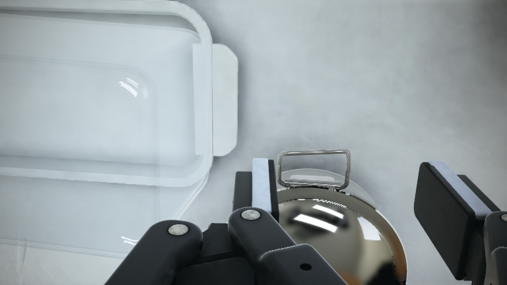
Relative to the hand, does pixel 168,7 fall on the left or right?
A: right
B: left
Answer: B
Please give the horizontal and the vertical move that line up the jaws with pixel 359,254.
A: 0.6 inches to the right, 2.0 inches down
B: 0.6 inches to the right, 2.0 inches up
Answer: A
Given the gripper's current pointing direction, how far ahead of the fingertips is pixel 377,251?
A: 1.3 inches
B: 2.1 inches
Answer: A
How far across, left or right, is pixel 377,251 from the jaws?
A: 1.0 inches to the left
B: 1.0 inches to the right
Answer: B
how about pixel 168,7, up or down from the gripper's centerline in the gripper cam?
A: down
B: up
Answer: B
Relative to the claw's center line in the wrist camera, how far up or down is pixel 377,251?
A: 2.0 inches down
B: 2.0 inches up
Answer: A
